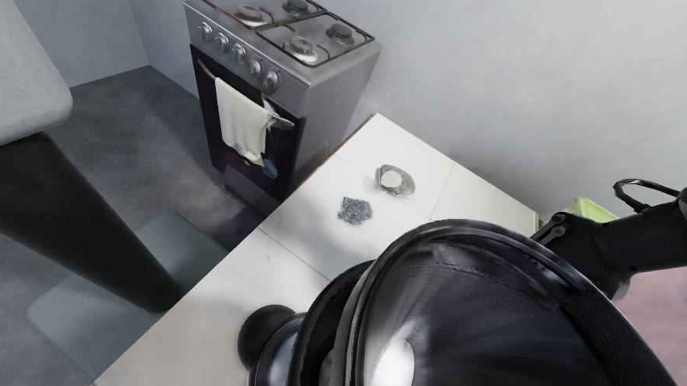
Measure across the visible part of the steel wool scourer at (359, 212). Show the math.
True size ≈ 7.3 cm
Opposite edges: (341, 205), (371, 217)
Apparent size = √((371 - 341)² + (217 - 205)²) = 32 px
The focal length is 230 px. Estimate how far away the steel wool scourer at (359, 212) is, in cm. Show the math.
Depth = focal length · true size / apparent size = 230 · 7.3 / 32 = 52.5 cm
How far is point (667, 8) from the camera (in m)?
0.589
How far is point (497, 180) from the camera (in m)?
1.061
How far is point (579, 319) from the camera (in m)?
0.108
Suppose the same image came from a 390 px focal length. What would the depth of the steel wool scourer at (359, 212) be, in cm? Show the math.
Depth = focal length · true size / apparent size = 390 · 7.3 / 32 = 89.0 cm
